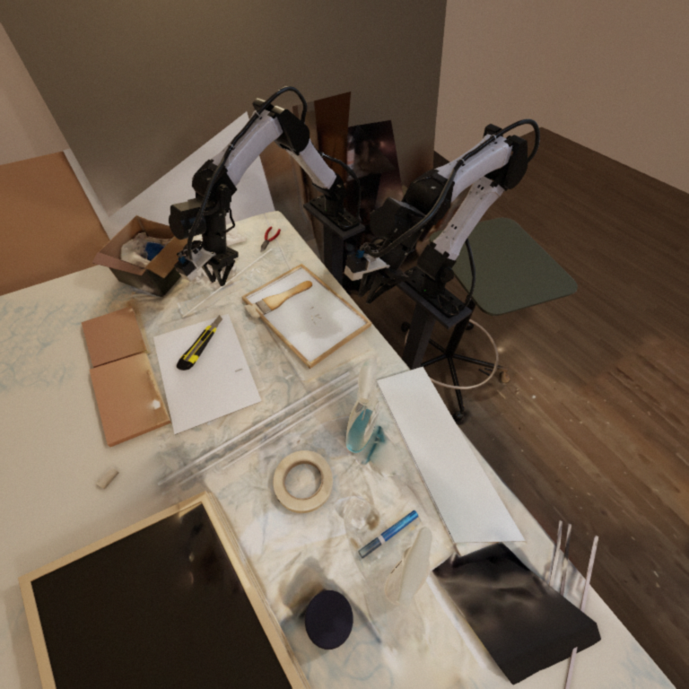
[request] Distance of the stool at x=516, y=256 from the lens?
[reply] about 142.0 cm
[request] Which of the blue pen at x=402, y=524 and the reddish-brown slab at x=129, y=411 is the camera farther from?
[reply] the reddish-brown slab
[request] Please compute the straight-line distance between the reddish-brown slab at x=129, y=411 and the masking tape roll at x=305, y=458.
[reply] about 41.0 cm
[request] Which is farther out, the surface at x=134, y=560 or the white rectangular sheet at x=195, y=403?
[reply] the white rectangular sheet at x=195, y=403
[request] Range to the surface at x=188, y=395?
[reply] about 89.8 cm
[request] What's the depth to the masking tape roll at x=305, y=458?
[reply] about 80.1 cm
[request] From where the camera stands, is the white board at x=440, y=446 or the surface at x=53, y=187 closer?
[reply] the white board at x=440, y=446
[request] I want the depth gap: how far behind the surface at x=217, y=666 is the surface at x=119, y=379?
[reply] about 33.0 cm
